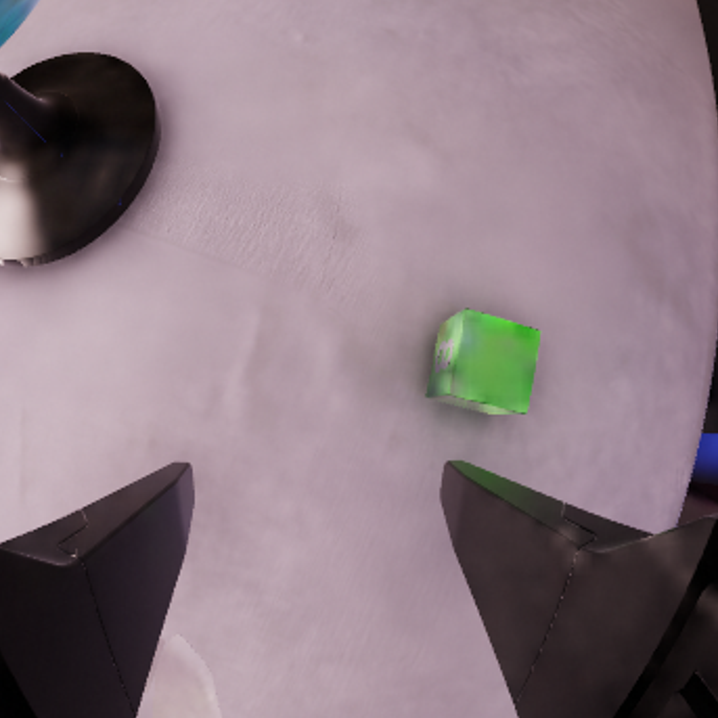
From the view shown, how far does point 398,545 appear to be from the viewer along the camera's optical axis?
16.0 cm

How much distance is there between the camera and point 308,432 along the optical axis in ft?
0.53

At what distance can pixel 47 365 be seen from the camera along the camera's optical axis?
0.493 ft

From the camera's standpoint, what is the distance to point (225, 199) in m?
0.17

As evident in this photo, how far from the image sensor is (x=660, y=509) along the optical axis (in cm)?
17.6

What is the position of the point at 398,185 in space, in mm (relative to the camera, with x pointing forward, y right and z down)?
(175, 16, -66)

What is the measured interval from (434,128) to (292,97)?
0.06 metres

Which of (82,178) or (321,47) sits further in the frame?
(321,47)

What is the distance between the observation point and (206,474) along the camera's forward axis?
6.06 inches

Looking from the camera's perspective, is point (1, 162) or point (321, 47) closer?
point (1, 162)

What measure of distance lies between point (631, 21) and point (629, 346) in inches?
8.13

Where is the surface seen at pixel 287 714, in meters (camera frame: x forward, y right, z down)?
(0.147, -0.023, 0.135)

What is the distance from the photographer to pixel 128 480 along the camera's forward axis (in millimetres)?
150

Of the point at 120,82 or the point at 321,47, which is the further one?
the point at 321,47

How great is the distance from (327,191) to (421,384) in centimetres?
7.8

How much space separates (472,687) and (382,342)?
141 millimetres

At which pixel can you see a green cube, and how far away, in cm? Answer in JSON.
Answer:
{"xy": [478, 377], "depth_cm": 14.2}

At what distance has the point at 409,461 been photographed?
0.537ft
